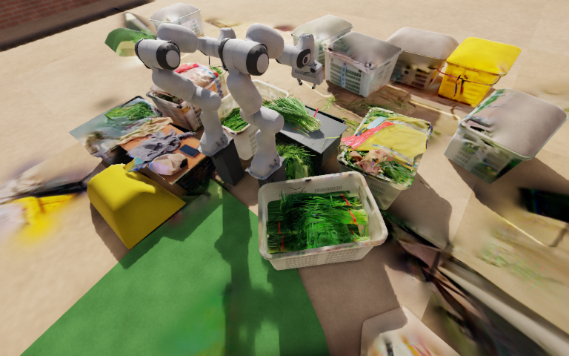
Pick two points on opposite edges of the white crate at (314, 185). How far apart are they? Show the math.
True size ~ 67.1 cm
Opposite edges: (258, 228), (379, 212)
Apparent size = sqrt((379 - 258)**2 + (228 - 212)**2) = 122 px
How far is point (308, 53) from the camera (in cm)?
114.3
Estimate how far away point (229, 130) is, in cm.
174.7
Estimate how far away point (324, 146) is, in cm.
164.3
